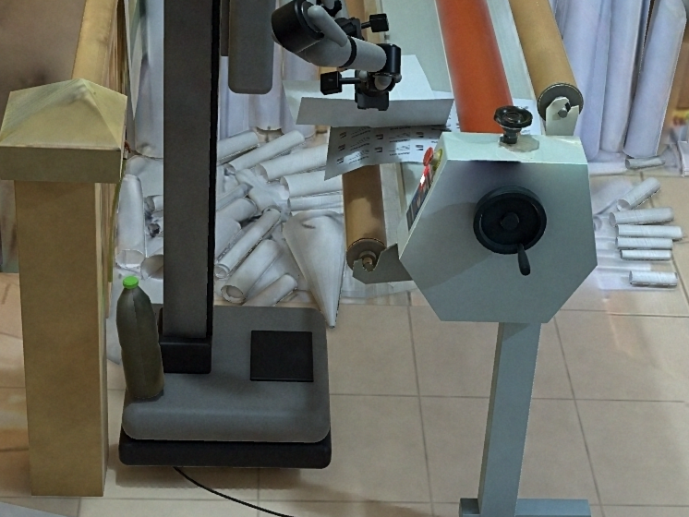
1. What depth would a depth sensor at the camera report for the orange laminator roller seen at 467,45? Answer in m.
3.68 meters.
2. What's the distance from my viewpoint to the grey laminator machine seen at 444,234? Answer in m.
3.20 meters.
3. what depth is the brown tube seen at 558,73 at
Answer in m.
3.24 meters.
4. If I'm looking through this camera, how far away is the spot at 306,510? Answer in m.
3.78 meters.
5. Range to the spot at 2,330? Answer in m.
4.31 meters.
6. dist the grey laminator machine seen at 444,234 to the spot at 653,174? Answer in m.
2.18 meters.
7. Okay, how far behind the spot at 517,169 does the spot at 677,8 sit? Answer in m.
1.88 meters.
